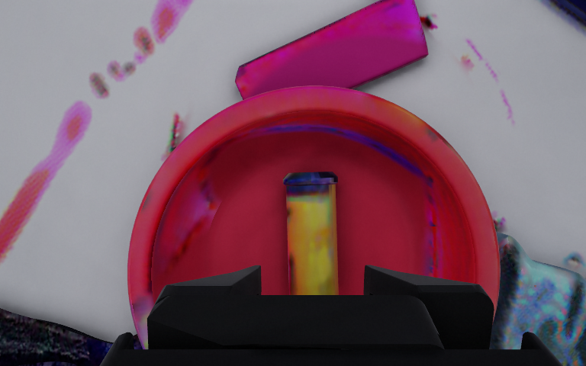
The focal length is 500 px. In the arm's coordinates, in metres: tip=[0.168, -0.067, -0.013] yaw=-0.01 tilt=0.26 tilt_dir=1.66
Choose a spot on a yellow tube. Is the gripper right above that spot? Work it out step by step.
Yellow tube: pixel (304, 239)
Going straight down, the gripper lands at: (311, 256)
Gap right in the image: about -0.004 m
Gap up in the image: about 0.009 m
Image right, in the arm's axes = (cos(yaw), sin(yaw)) = (cos(-0.01), sin(-0.01)) = (1.000, -0.010)
Image up, in the arm's axes = (-sin(yaw), cos(yaw)) = (0.010, 1.000)
Move = gap right * image right + gap up * image up = -0.004 * (1.000, -0.010) + 0.009 * (0.010, 1.000) = (-0.004, 0.009) m
Target = tip + move = (0.168, -0.067) + (-0.004, 0.009) = (0.164, -0.058) m
Length of the move = sqrt((-0.004)^2 + 0.009^2) = 0.010 m
Lined up (within 0.02 m)? 0.010 < 0.02, so yes
